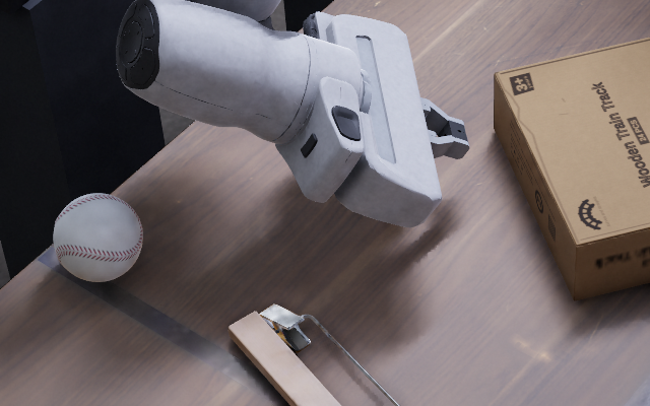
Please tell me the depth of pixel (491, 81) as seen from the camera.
Around 1.8 meters

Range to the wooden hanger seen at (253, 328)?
Around 1.6 meters

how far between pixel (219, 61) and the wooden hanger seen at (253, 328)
Around 0.2 meters

